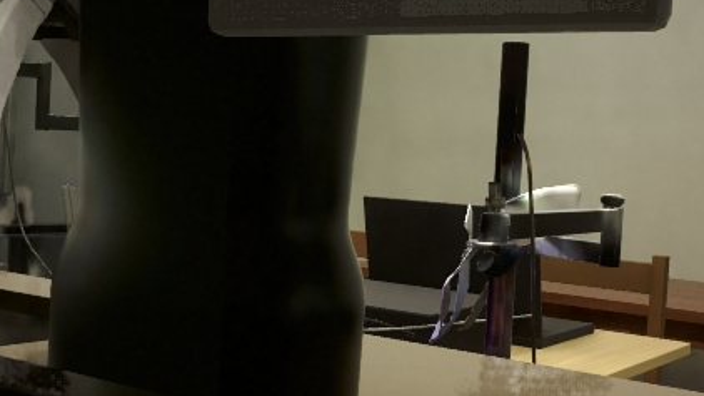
Looking through the camera, the spot at (155, 171) is about 31.4 cm away.
From where the picture was taken, the spot at (192, 281) is about 30.8 cm away.
Between the spot at (396, 264) and the spot at (80, 62), the one that lies farther from the camera is the spot at (396, 264).
Going straight from the spot at (155, 171) to the spot at (262, 147) covers 3.1 cm.
